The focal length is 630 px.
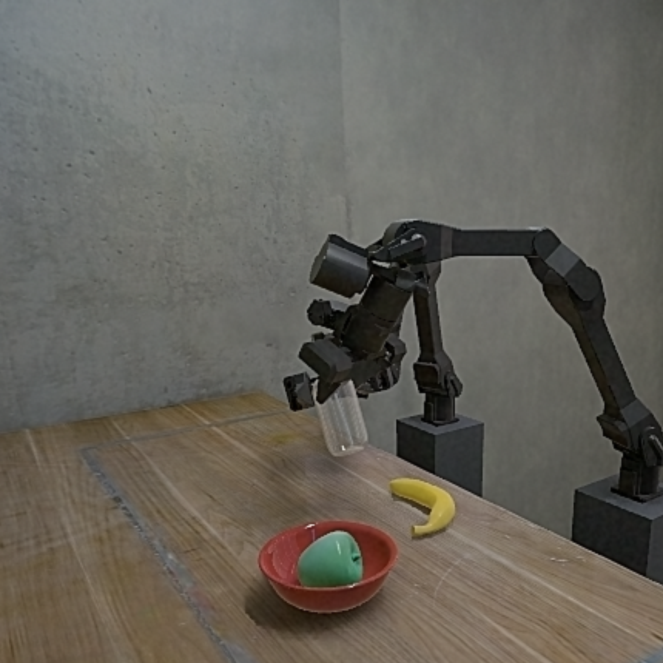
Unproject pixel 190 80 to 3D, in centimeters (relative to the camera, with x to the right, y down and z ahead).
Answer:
(-32.1, -57.4, 156.0)

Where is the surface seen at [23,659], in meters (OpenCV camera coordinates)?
(-0.312, 0.334, 0.636)

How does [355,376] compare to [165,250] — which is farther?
[165,250]

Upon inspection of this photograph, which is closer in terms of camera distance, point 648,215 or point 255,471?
point 255,471

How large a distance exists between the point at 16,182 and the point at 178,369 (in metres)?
0.521

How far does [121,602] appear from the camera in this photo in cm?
73.0

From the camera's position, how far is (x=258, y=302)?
1.682 meters

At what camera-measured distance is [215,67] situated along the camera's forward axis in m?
1.584

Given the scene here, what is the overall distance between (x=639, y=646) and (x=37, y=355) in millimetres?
1316

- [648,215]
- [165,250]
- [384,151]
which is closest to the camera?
[165,250]

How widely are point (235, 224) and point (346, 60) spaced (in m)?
0.535

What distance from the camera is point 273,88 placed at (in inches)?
65.15

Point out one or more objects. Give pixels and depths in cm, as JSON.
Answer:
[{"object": "banana", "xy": [417, 487], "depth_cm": 94.4}, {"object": "spray bottle", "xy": [341, 426], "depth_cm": 87.5}]

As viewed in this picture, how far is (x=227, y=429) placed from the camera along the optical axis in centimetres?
138.4

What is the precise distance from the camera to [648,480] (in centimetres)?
92.6

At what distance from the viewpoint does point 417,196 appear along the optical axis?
1.886m

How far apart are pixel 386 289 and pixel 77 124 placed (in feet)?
3.203

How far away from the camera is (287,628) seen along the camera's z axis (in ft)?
2.160
